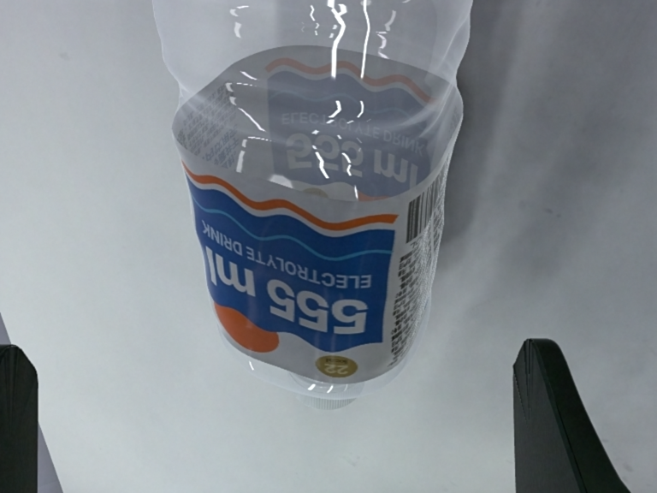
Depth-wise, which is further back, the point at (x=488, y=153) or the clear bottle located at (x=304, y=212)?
the point at (x=488, y=153)
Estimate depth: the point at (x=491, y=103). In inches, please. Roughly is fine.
7 in
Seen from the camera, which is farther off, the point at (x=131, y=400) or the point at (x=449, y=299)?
the point at (x=131, y=400)
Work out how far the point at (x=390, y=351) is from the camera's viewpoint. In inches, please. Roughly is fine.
7 in
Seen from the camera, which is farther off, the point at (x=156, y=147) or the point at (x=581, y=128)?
the point at (x=156, y=147)
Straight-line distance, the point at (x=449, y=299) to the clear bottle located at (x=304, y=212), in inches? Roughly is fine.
4 in
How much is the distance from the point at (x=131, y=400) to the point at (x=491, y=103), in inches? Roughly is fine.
14 in
